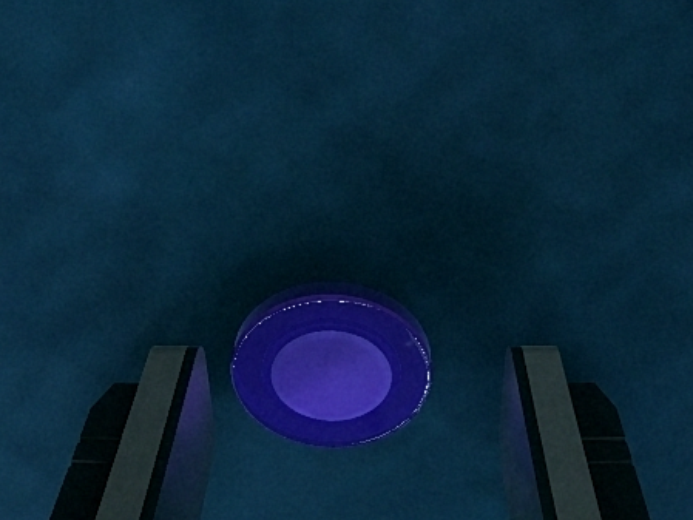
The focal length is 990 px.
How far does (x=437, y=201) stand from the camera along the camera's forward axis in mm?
136

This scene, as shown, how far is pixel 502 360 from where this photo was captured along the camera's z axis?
0.501ft

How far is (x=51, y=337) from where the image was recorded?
0.153 meters

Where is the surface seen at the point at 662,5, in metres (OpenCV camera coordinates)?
(0.039, -0.031, 0.119)

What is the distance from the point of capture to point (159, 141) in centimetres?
13.2

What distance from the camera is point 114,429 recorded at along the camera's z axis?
0.132 meters

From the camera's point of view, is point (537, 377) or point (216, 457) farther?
point (216, 457)

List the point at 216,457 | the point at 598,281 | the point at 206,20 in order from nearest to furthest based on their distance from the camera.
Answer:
the point at 206,20, the point at 598,281, the point at 216,457

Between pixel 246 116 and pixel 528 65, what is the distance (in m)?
0.037

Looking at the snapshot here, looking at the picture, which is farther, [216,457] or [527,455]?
[216,457]

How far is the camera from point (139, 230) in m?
0.141

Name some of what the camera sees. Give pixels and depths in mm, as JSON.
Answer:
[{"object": "purple disc", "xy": [309, 360], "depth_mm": 145}]

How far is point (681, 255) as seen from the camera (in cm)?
14.0

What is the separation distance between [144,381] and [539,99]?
0.064 metres

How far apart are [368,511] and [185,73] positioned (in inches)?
3.41

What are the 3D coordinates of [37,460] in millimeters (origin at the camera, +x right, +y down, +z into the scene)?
(-52, 34, 169)

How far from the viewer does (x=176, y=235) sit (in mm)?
141

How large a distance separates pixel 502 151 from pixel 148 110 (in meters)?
0.047
